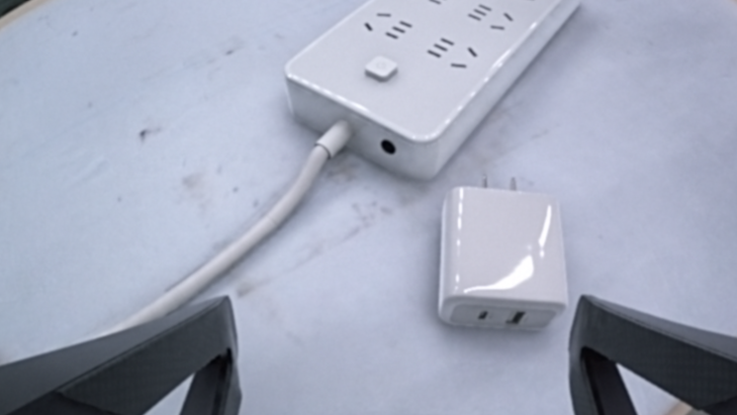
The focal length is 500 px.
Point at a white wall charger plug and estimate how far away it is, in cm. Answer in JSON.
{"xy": [504, 227], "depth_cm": 18.2}
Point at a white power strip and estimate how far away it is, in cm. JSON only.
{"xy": [387, 66], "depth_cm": 21.6}
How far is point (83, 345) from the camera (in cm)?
6.0
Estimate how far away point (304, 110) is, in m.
0.234
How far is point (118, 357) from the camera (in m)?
0.056
